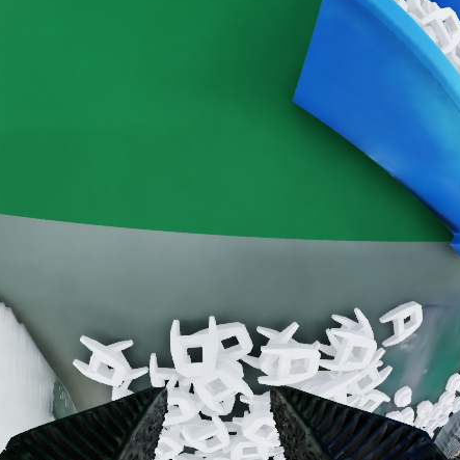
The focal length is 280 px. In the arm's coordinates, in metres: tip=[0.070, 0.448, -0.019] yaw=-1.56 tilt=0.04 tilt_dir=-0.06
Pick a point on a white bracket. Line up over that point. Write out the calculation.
White bracket: at (211, 355)
Spot straight below the gripper: (216, 337)
Gap right in the picture ≈ -0.002 m
Gap up in the picture ≈ -0.005 m
Picture right, in the arm's axes = (cos(yaw), sin(yaw)) = (cos(-1.56), sin(-1.56)) = (0.011, -1.000)
Picture up, in the arm's axes = (-sin(yaw), cos(yaw)) = (1.000, 0.011)
Move = gap right × picture right + gap up × picture up = -0.002 × (0.011, -1.000) + (-0.005) × (1.000, 0.011) = (-0.005, 0.002) m
Target = tip + move = (0.070, 0.448) + (-0.005, 0.002) = (0.065, 0.450) m
Distance to move = √((-0.005)² + 0.002²) = 0.005 m
Lined up before the move (within 0.02 m)? 0.005 < 0.02, so yes
